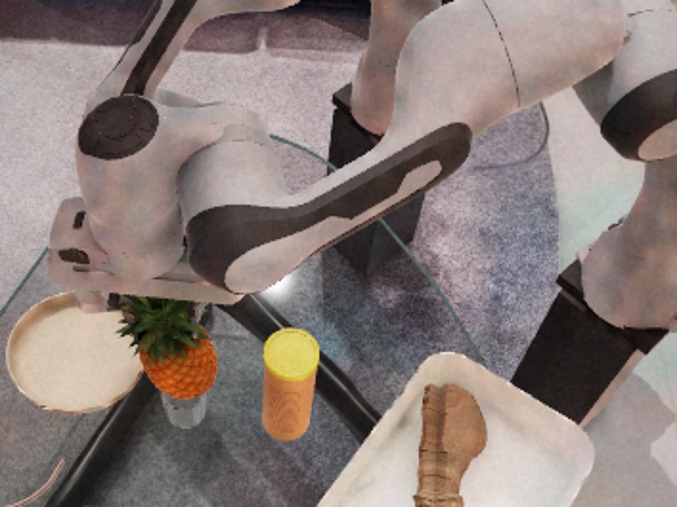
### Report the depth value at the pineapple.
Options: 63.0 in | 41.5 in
41.5 in

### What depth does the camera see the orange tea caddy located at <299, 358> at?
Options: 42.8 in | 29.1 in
42.8 in

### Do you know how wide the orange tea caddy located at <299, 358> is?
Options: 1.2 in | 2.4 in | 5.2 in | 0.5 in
2.4 in

